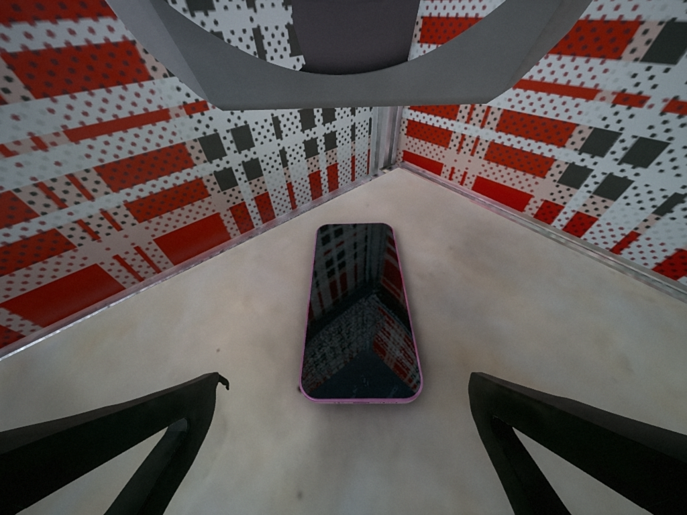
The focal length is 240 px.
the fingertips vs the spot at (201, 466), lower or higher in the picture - higher
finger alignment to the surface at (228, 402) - 6.5 centimetres left, 4.3 centimetres down
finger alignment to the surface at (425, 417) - 4.7 centimetres right, 4.6 centimetres down
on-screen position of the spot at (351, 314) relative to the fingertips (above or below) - above
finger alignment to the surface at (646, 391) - 17.5 centimetres right, 3.5 centimetres down
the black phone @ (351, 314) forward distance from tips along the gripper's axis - 7.7 centimetres
